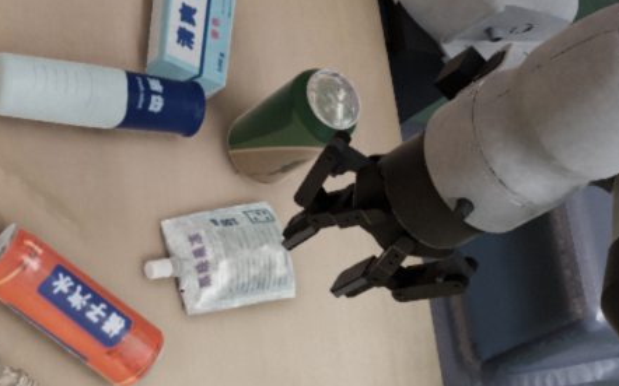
Which is closer to where the photo was taken from, the orange red drink can at x=52, y=297 or the spot at x=563, y=24?
Options: the spot at x=563, y=24 | the orange red drink can at x=52, y=297
-> the orange red drink can at x=52, y=297
What's the range from the camera to the green drink can at x=262, y=150?
Options: 2 ft | 5 ft | 16 ft | 9 ft
-> 5 ft
Is the silvery drink pouch at x=227, y=269 less than 3 ft away from where the picture was taken?
Options: No | Yes
-> No
Along the viewing direction, how far away is the spot at x=294, y=350?
Options: 5 ft | 2 ft | 3 ft | 1 ft
-> 5 ft
From where the camera stands, is the spot at x=531, y=58 or the spot at x=149, y=6 closer?
Options: the spot at x=149, y=6 | the spot at x=531, y=58
-> the spot at x=531, y=58
How far off is the light blue soap box at x=181, y=37 from whoever took this picture?
Options: 7 ft | 3 ft | 12 ft | 5 ft
-> 5 ft
Pick the nearer of the spot at x=432, y=16 and the spot at x=158, y=94.
Options: the spot at x=432, y=16 | the spot at x=158, y=94
-> the spot at x=158, y=94
